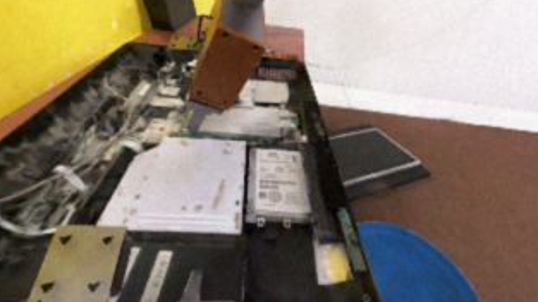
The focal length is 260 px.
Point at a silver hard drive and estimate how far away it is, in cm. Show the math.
Location: (279, 181)
Endpoints: (247, 186), (309, 189)
Apparent span = √((309 - 247)² + (189 - 186)²) = 62 px
Real span ≈ 6.8 cm
Distance from the camera = focal length · real span / apparent span = 260 · 6.8 / 62 = 28.5 cm
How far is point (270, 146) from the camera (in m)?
0.34
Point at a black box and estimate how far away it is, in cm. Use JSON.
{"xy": [171, 4], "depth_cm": 70.2}
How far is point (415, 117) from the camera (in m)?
1.41
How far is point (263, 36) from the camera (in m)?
0.23
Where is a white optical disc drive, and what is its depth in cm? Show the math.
Location: (184, 175)
Endpoints: (117, 187), (243, 194)
Apparent span = √((243 - 117)² + (194 - 187)²) = 126 px
Real span ≈ 12.8 cm
Distance from the camera = focal length · real span / apparent span = 260 · 12.8 / 126 = 26.4 cm
